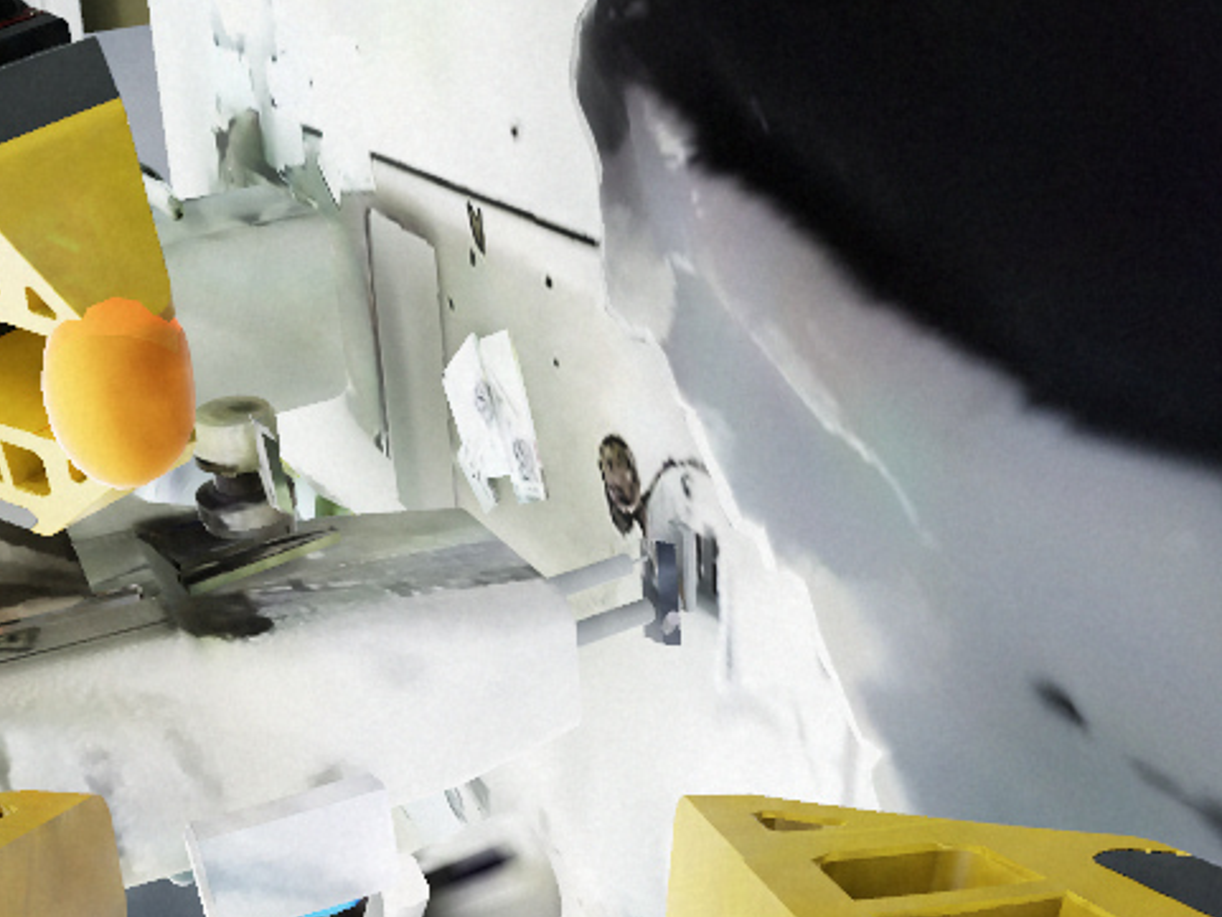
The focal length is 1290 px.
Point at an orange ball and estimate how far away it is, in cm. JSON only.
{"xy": [115, 428], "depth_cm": 18.7}
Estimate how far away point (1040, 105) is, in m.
0.211
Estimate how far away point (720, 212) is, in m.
0.302
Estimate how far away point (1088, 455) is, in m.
0.210
